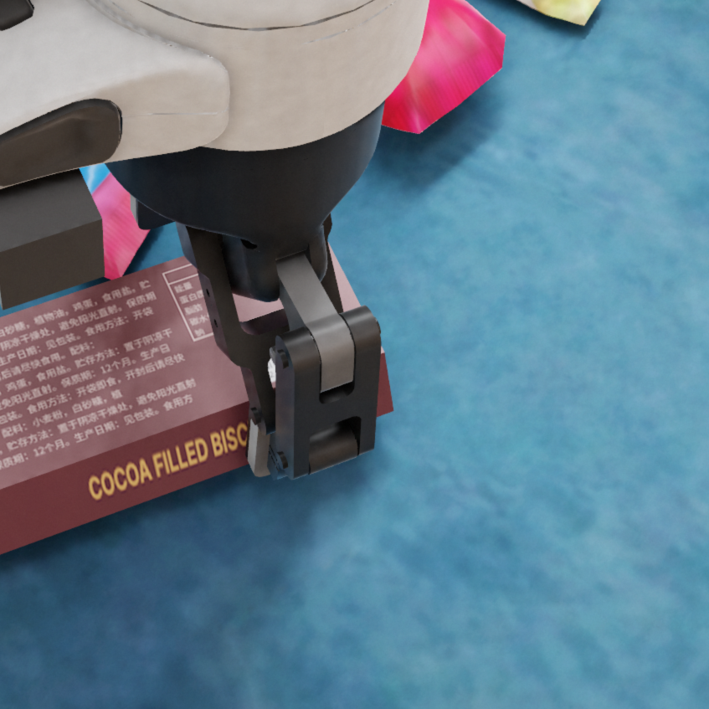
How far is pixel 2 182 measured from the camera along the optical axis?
0.46m

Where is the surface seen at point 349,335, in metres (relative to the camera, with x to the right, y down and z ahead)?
(-0.001, -0.005, 0.526)

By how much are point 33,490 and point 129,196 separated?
0.395ft

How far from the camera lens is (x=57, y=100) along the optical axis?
1.466 ft

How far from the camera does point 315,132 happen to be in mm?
478

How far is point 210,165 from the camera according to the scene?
495mm

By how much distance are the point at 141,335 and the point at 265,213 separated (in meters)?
0.12

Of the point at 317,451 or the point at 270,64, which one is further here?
the point at 317,451

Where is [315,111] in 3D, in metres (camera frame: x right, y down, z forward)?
(-0.009, -0.054, 0.470)

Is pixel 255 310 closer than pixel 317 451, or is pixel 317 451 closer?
pixel 317 451

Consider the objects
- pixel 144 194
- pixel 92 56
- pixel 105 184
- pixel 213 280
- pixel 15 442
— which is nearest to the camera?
pixel 92 56

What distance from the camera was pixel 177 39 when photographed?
1.461 ft

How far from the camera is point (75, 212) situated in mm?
469

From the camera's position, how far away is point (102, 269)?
0.49 m

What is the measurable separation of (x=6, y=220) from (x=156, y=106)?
0.141 feet

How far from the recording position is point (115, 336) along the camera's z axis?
0.62 metres

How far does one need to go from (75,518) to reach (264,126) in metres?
0.18

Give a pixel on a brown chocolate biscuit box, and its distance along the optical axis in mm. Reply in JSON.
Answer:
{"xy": [1, 392], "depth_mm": 608}
